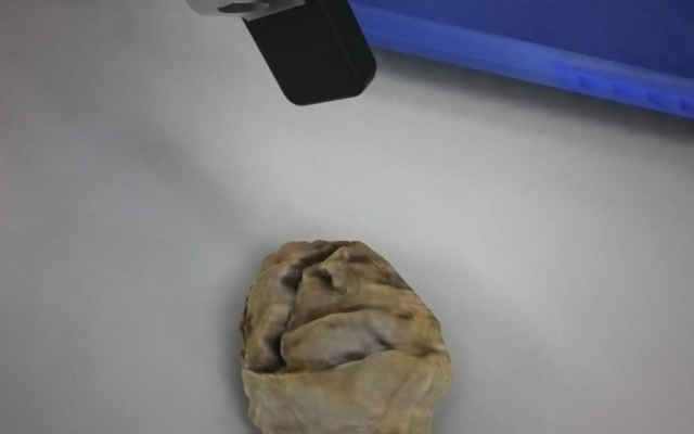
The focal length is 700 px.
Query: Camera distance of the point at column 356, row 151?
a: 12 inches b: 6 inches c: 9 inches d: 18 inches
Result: a
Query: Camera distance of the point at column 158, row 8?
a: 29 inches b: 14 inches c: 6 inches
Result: b
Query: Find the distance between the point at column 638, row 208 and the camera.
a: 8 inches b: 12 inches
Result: b
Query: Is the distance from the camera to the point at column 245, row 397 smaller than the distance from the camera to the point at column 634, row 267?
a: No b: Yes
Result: b
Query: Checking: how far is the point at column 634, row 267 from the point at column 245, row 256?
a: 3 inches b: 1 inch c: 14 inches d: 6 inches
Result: d
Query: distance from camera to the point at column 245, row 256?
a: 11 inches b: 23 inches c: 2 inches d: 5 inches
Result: a
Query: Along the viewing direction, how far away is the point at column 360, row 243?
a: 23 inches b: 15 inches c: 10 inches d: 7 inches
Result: c
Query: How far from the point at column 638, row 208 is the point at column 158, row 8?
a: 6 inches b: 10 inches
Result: b
